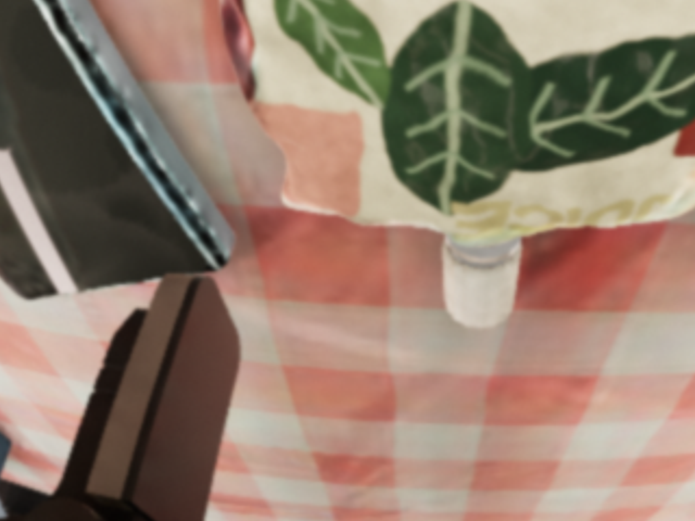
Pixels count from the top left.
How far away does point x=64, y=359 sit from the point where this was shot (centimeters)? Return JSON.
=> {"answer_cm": 20.2}
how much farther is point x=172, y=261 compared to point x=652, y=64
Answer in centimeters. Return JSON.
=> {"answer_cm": 6.4}
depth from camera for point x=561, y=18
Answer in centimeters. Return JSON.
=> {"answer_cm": 6.6}
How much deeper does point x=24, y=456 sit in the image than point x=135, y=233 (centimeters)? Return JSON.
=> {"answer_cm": 17.8}
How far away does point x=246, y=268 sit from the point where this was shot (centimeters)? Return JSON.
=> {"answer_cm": 14.6}
